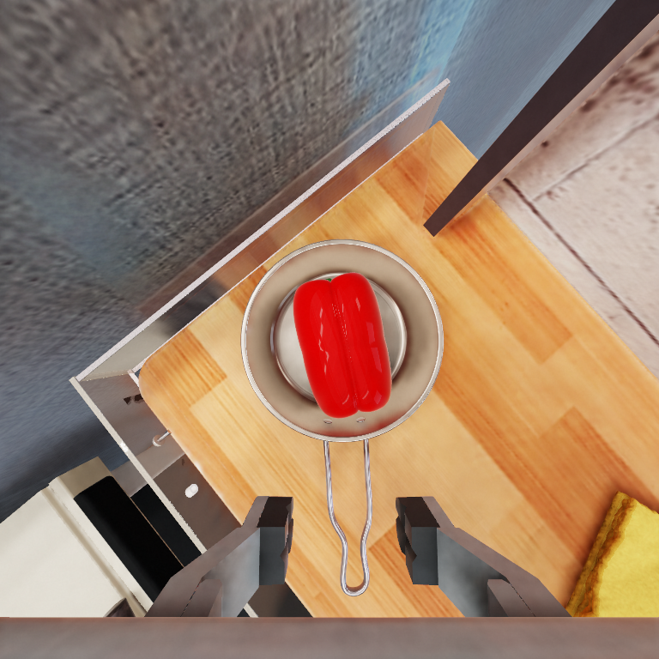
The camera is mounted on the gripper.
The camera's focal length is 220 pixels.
### Can you estimate how far the red bell pepper at [351, 387] is from the surface at [599, 164]?
151 mm or so.

### Say the depth of the red bell pepper at [351, 387].
Roughly 96 mm from the viewpoint.

### Judge whether the surface at [599, 164] lies more than 200 mm away from the camera.
No

### I'd like the distance from the camera to the surface at [74, 139].
The depth is 63 mm.

### Depth of the surface at [25, 399] from the viewer?
That's 133 mm.

### The surface at [173, 236] or the surface at [78, 244], farther from camera?
The surface at [173, 236] lies farther out.

